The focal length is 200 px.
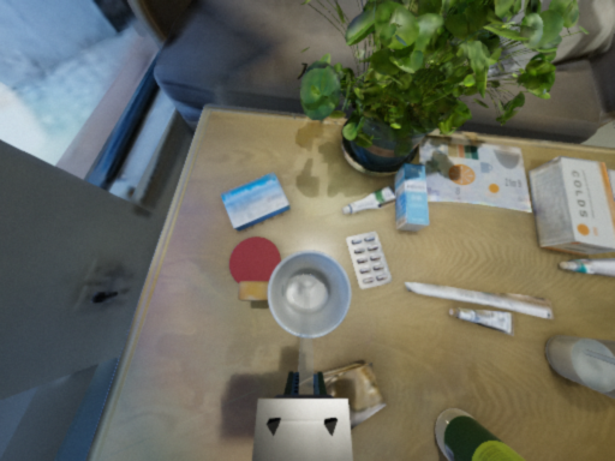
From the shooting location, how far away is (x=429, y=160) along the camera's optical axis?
40.2 cm

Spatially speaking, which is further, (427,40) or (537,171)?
(537,171)

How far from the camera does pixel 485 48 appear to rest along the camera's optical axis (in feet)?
0.67

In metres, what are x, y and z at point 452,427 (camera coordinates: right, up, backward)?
(0.188, -0.257, -0.258)

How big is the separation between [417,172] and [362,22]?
0.23 meters

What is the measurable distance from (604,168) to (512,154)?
0.406 ft

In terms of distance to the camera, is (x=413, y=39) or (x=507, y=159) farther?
(x=507, y=159)

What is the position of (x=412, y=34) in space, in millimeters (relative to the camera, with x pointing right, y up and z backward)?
(90, 169, -171)

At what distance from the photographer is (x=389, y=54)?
0.20 metres

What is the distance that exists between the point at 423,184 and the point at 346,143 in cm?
16.9

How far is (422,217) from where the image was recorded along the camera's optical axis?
1.068ft

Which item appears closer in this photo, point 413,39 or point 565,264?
point 413,39

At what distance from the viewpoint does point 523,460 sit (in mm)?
202

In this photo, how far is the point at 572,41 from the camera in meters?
0.68

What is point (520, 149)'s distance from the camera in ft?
1.35

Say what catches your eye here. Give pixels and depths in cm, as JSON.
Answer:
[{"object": "green potted plant", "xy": [388, 129], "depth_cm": 28.4}, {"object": "white printed paper leaflet", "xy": [490, 175], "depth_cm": 39.4}, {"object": "translucent stirrer", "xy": [306, 283], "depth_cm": 27.7}, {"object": "long white paper packet", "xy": [526, 303], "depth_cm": 32.8}]

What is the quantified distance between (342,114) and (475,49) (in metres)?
0.15

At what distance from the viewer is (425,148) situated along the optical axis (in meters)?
0.41
